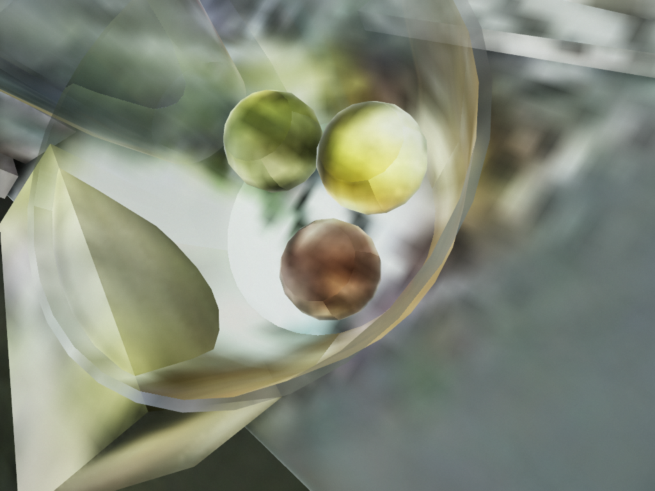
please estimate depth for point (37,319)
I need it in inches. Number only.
5.1
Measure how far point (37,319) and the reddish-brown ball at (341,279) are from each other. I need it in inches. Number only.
3.6
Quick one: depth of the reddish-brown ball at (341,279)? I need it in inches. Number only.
5.4
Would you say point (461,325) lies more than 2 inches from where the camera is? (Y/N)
Y
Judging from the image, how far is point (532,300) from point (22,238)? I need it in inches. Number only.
6.6
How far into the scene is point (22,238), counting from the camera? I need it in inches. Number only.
5.6
